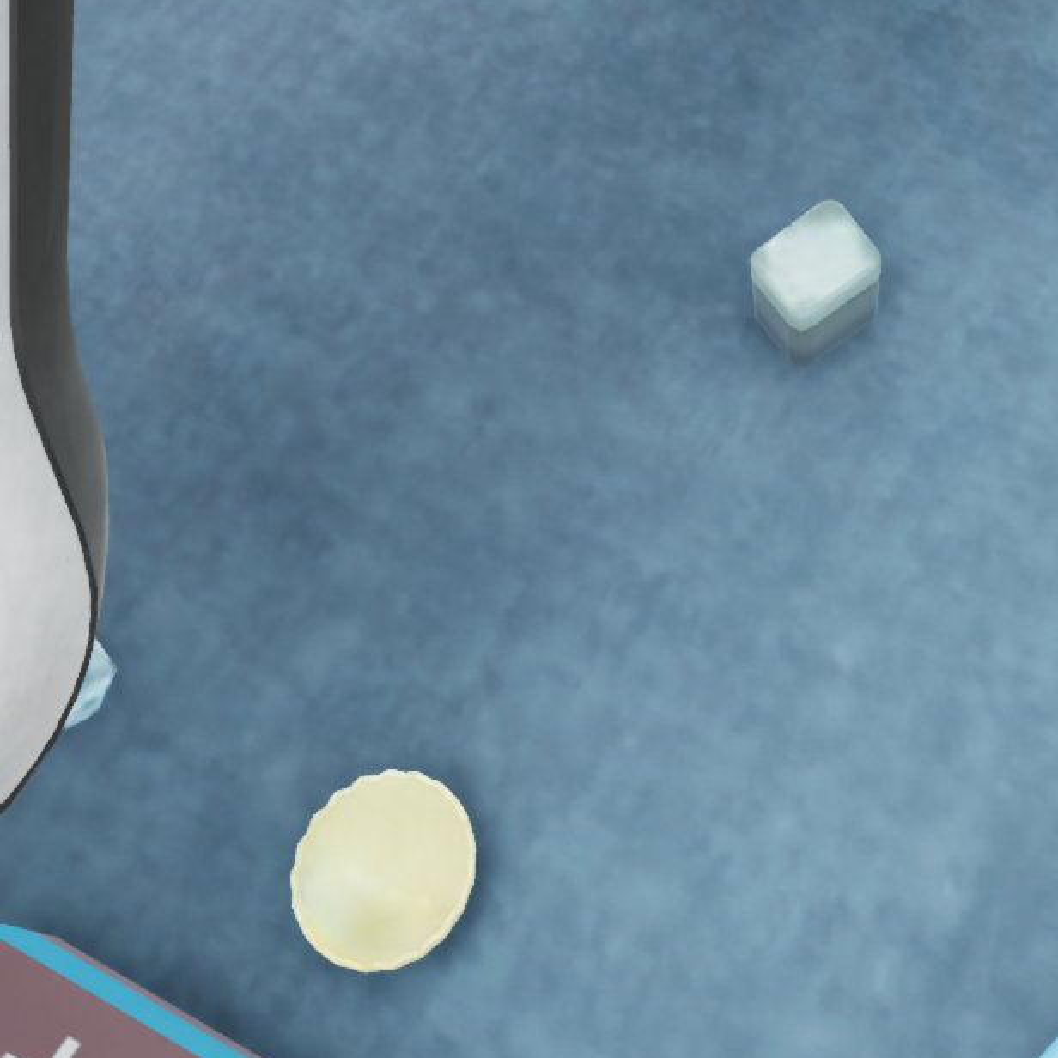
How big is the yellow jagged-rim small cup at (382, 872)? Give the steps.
Actual size ≈ 5.0 cm
Edges: (314, 947), (453, 796)
Apparent size = √((453 − 314)² + (947 − 796)²) = 205 px
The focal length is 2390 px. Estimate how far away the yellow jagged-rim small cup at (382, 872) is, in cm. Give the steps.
Depth = focal length × actual size / apparent size = 2390 × 5.0 / 205 = 58.3 cm
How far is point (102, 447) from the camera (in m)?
0.351
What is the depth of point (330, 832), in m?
0.602
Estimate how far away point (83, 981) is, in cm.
56.2
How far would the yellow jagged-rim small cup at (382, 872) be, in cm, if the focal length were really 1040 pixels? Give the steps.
Depth = focal length × actual size / apparent size = 1040 × 5.0 / 205 = 25.4 cm
